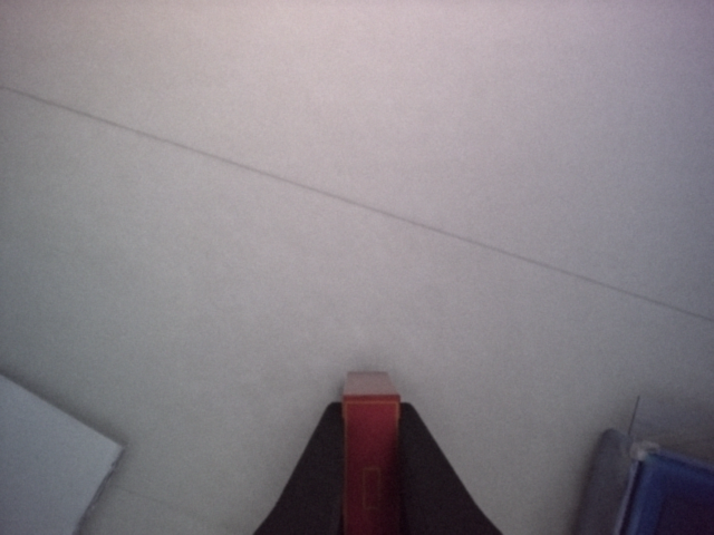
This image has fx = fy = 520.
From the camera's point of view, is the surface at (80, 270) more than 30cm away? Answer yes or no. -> No
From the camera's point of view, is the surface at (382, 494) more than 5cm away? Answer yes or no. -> Yes
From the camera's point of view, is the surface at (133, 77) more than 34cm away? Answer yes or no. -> No
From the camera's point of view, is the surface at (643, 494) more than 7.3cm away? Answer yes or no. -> Yes
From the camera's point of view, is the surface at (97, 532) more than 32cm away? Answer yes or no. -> No
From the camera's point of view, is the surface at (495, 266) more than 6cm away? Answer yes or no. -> Yes
